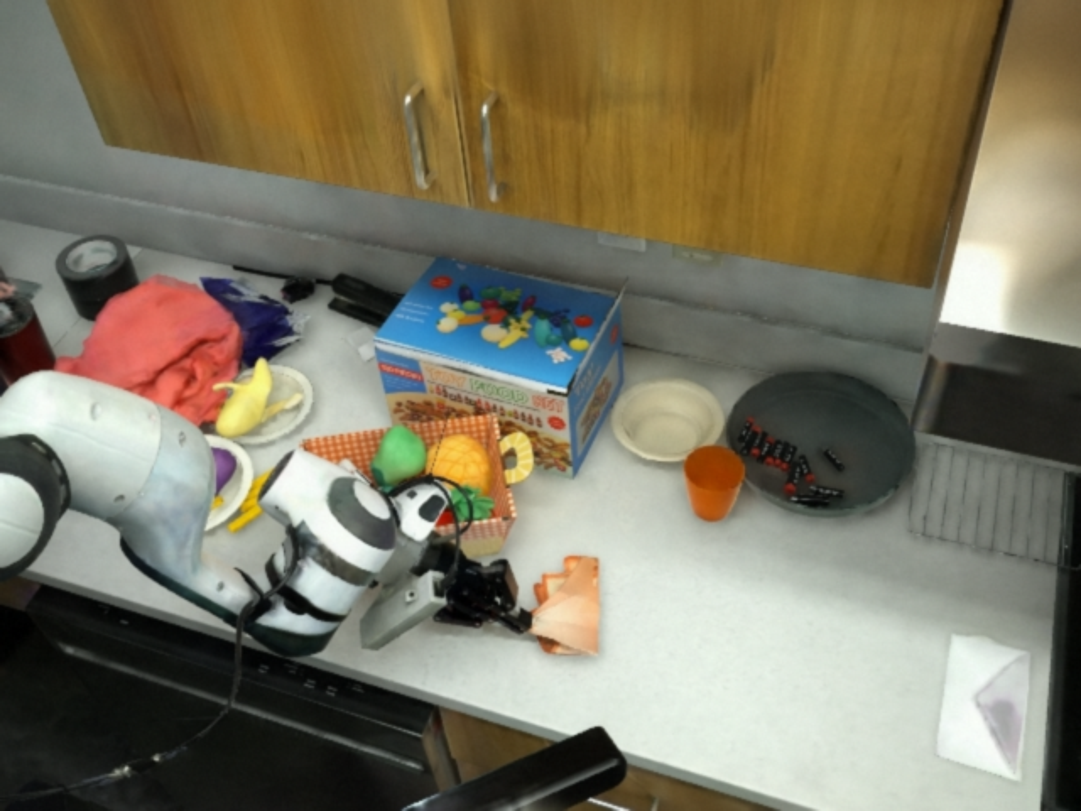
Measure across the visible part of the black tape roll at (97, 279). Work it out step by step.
Actual span ≈ 11.1 cm
Edge pixels: (62, 282), (129, 253)
Span in the image = sqrt((129 - 62)^2 + (282 - 253)^2) = 73 px
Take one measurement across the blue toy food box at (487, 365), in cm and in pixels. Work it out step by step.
Actual span ≈ 35.8 cm
Edge pixels: (375, 353), (623, 380)
Span in the image = sqrt((623 - 375)^2 + (380 - 353)^2) = 249 px
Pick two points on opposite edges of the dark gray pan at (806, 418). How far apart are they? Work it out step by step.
Actual span ≈ 25.1 cm
Edge pixels: (726, 444), (915, 444)
Span in the image = 915 - 726 = 189 px
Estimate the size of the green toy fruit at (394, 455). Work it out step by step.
Actual span ≈ 7.9 cm
Edge pixels: (370, 468), (423, 441)
Span in the image = sqrt((423 - 370)^2 + (468 - 441)^2) = 59 px
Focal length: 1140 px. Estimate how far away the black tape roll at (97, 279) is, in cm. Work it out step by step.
Depth = focal length * actual span / span in the image = 1140 * 11.1 / 73 = 173.3 cm
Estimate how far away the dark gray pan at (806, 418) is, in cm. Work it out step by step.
Depth = focal length * actual span / span in the image = 1140 * 25.1 / 189 = 151.4 cm
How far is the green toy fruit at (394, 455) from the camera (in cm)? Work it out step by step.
Depth = focal length * actual span / span in the image = 1140 * 7.9 / 59 = 152.6 cm
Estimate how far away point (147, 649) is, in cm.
149.3
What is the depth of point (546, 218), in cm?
114.3
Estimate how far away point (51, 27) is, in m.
1.688
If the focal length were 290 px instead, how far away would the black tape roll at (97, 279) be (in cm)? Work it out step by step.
Depth = focal length * actual span / span in the image = 290 * 11.1 / 73 = 44.1 cm
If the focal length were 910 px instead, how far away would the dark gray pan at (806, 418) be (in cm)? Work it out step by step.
Depth = focal length * actual span / span in the image = 910 * 25.1 / 189 = 120.9 cm
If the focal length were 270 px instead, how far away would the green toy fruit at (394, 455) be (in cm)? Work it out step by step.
Depth = focal length * actual span / span in the image = 270 * 7.9 / 59 = 36.2 cm
